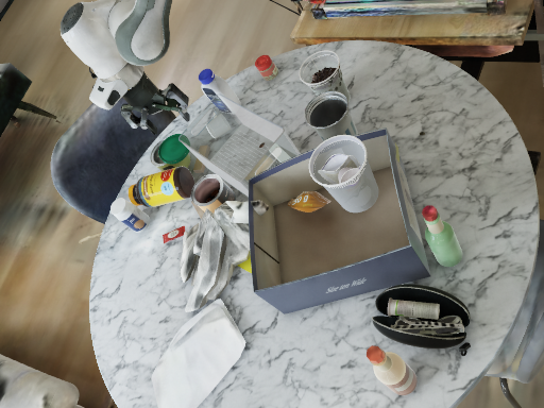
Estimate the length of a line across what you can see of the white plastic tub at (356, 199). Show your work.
Real span ≈ 16.5 cm
Edges: (321, 143), (377, 199)
Apparent span = sqrt((377 - 321)^2 + (199 - 143)^2) = 79 px
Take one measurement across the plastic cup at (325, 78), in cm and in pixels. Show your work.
Real span ≈ 8.1 cm
Edges: (306, 84), (340, 74)
Apparent span = sqrt((340 - 306)^2 + (84 - 74)^2) = 35 px
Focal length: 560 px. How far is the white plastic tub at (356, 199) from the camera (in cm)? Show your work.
Depth = focal length * real span / apparent span = 560 * 16.5 / 79 = 117.0 cm
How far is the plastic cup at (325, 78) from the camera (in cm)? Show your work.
Depth = focal length * real span / apparent span = 560 * 8.1 / 35 = 129.6 cm
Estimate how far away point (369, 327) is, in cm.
103.2
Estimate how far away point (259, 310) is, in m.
1.152
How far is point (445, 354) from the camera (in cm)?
95.0
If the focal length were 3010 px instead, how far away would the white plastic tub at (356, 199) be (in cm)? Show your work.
Depth = focal length * real span / apparent span = 3010 * 16.5 / 79 = 628.7 cm
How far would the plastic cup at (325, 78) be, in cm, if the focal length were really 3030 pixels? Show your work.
Depth = focal length * real span / apparent span = 3030 * 8.1 / 35 = 701.2 cm
